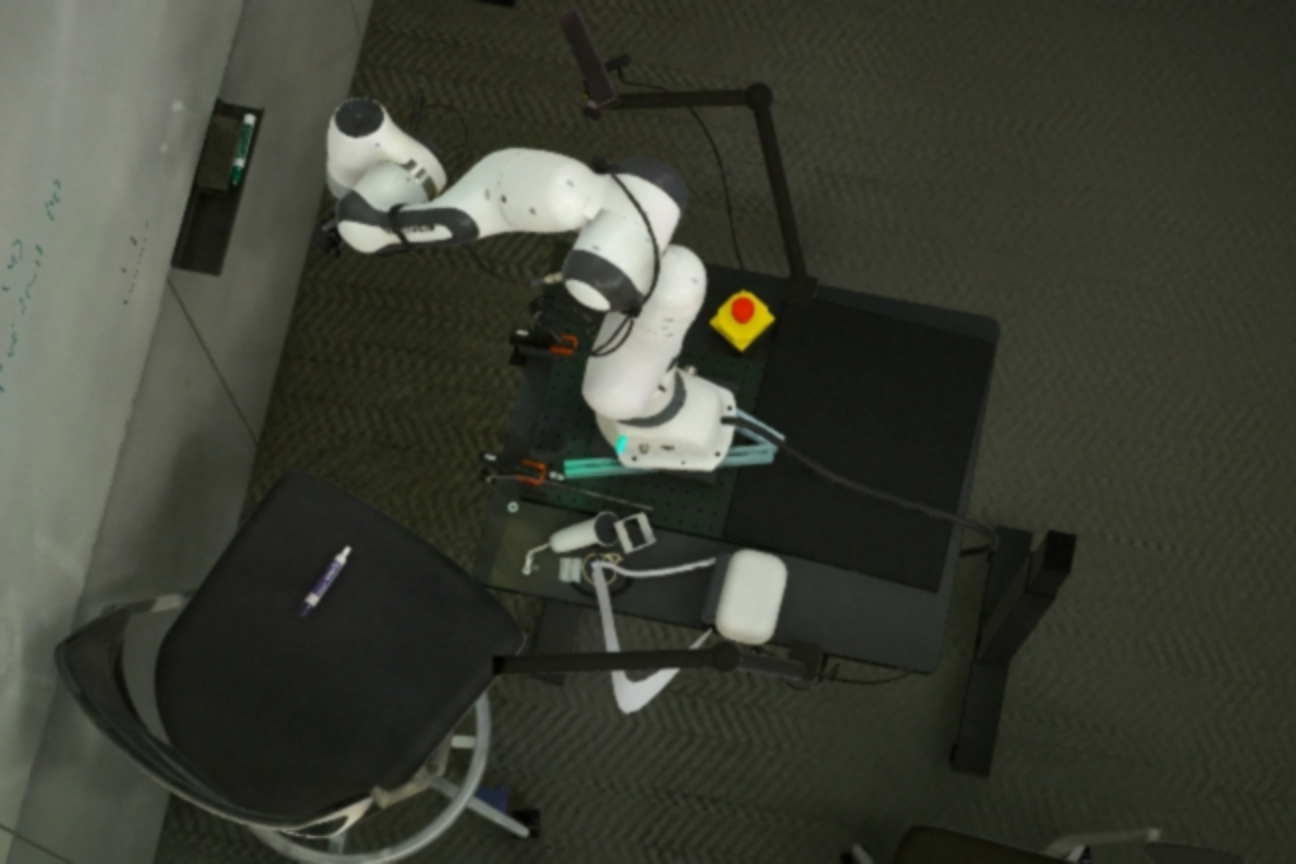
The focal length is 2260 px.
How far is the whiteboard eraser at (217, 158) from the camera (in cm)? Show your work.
Real size ≈ 13.3 cm
Opposite edges: (209, 193), (228, 118)
Size in the image = sqrt((228 - 209)^2 + (193 - 118)^2) = 77 px
Depth = focal length * real size / size in the image = 2260 * 13.3 / 77 = 390.4 cm
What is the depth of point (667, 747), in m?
4.35
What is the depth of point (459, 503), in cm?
449.7
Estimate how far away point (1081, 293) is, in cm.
465.4
